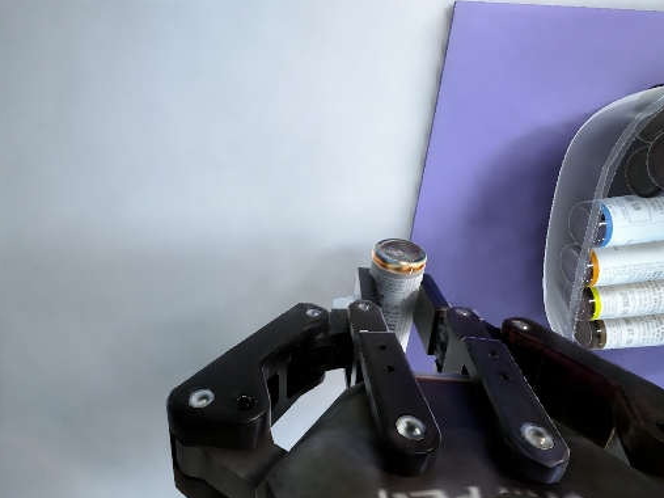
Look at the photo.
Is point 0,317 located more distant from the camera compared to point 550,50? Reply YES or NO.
YES
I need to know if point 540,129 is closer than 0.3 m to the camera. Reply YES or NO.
YES
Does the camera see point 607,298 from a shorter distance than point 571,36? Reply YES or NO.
NO
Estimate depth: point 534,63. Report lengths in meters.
0.152
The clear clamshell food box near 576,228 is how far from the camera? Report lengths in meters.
0.153
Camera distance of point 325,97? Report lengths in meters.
0.164
